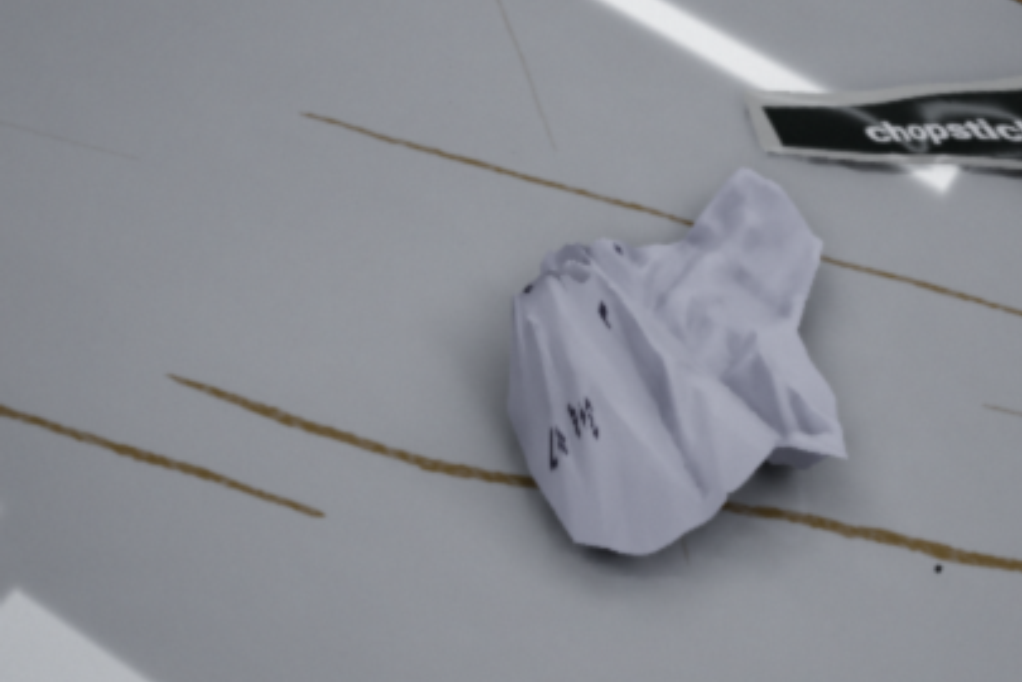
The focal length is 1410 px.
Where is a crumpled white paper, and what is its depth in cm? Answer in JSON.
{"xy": [725, 359], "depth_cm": 48.5}
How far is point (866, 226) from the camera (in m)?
0.54
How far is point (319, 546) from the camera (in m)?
0.46
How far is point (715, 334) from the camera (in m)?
0.49
